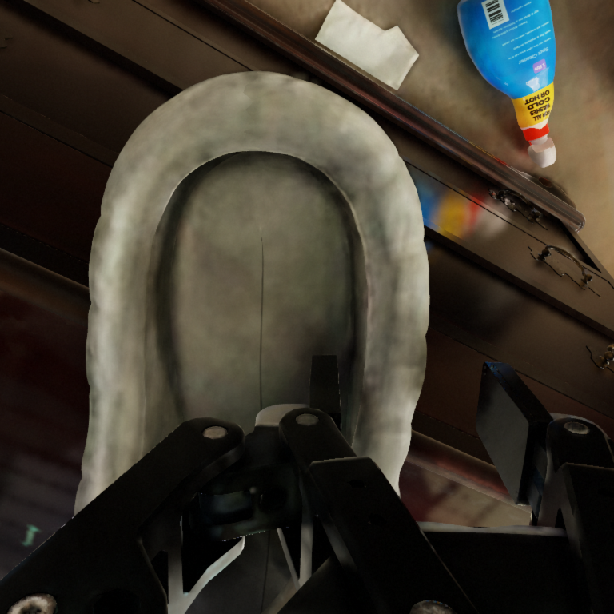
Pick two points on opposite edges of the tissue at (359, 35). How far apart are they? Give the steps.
True span ≈ 14.3 cm
Edge pixels: (327, 15), (410, 66)
Span in the image = √((410 − 327)² + (66 − 15)²) = 97 px
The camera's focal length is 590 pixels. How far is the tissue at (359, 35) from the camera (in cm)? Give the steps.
Distance = focal length × true span ÷ span in the image = 590 × 14.3 ÷ 97 = 87.0 cm
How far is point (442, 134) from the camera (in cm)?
83.9
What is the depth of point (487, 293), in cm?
47.8
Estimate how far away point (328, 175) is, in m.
0.142
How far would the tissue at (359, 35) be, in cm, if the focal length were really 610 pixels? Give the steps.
Distance = focal length × true span ÷ span in the image = 610 × 14.3 ÷ 97 = 89.9 cm
